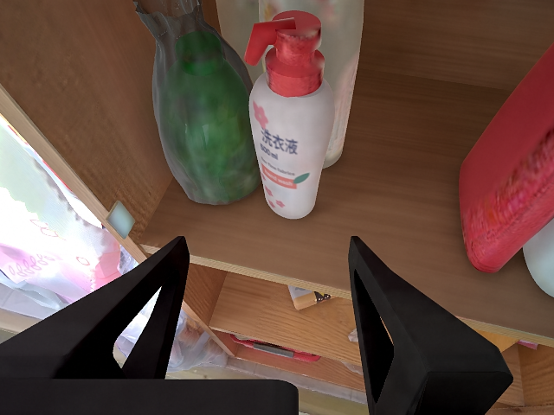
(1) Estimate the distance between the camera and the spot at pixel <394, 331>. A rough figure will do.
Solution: I'd estimate 9 centimeters.
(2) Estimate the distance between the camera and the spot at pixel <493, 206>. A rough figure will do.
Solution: I'd estimate 22 centimeters.
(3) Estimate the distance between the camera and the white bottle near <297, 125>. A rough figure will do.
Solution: I'd estimate 19 centimeters.
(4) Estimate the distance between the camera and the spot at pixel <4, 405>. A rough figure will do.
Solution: I'd estimate 7 centimeters.
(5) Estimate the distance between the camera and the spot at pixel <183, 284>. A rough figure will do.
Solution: I'd estimate 14 centimeters.
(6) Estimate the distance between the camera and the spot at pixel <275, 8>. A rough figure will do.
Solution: I'd estimate 20 centimeters.
